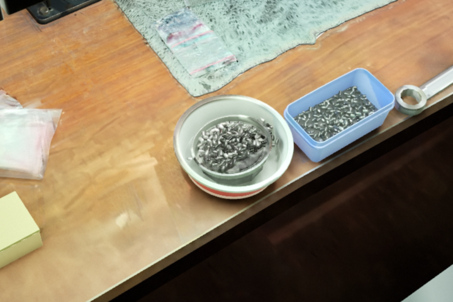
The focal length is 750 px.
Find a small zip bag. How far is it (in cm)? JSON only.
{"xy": [4, 100], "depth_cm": 97.9}
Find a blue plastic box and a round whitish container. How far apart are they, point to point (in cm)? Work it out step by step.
Blue plastic box: pixel (384, 100), depth ≈ 97.9 cm
Round whitish container: pixel (246, 149), depth ≈ 92.0 cm
Difference across the image ≈ 19.5 cm
Depth difference = 97.9 - 92.0 = 5.9 cm
Straight-line distance = √(difference across the image² + depth difference²) = √(19.5² + 5.9²) = 20.4 cm
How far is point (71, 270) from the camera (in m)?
0.842
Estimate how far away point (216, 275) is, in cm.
168.1
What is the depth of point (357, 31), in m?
1.098
